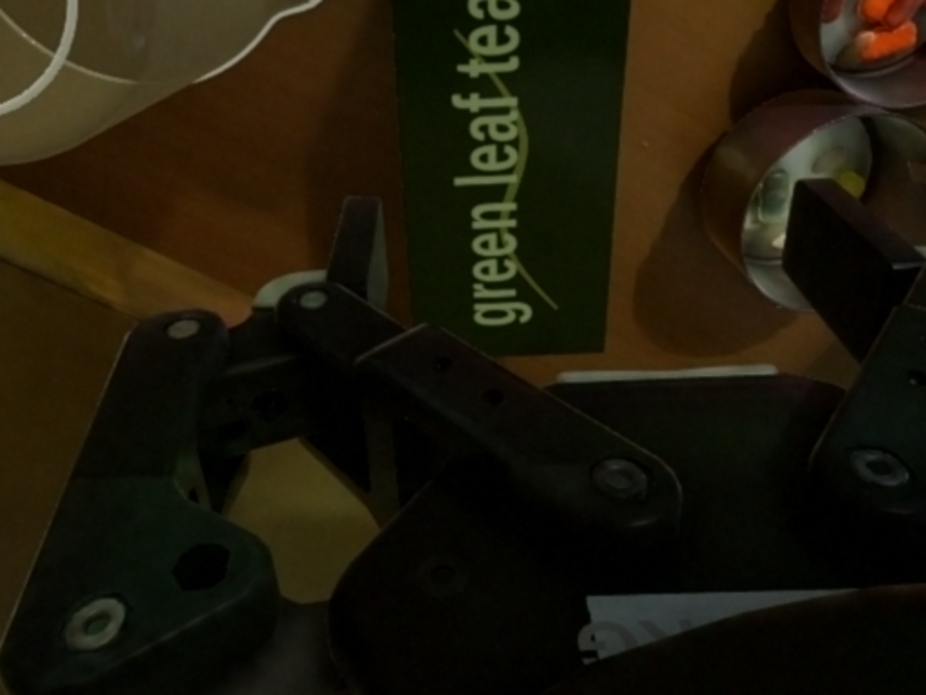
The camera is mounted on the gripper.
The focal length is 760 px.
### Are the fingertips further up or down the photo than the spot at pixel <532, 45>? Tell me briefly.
In the photo, the fingertips appear further down.

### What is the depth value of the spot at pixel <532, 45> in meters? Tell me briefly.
Looks like 0.220 metres.

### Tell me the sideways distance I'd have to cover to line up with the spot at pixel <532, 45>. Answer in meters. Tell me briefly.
Probably 0.004 metres to the left.

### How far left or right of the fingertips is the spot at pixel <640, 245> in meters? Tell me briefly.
0.060 metres to the right, approximately.

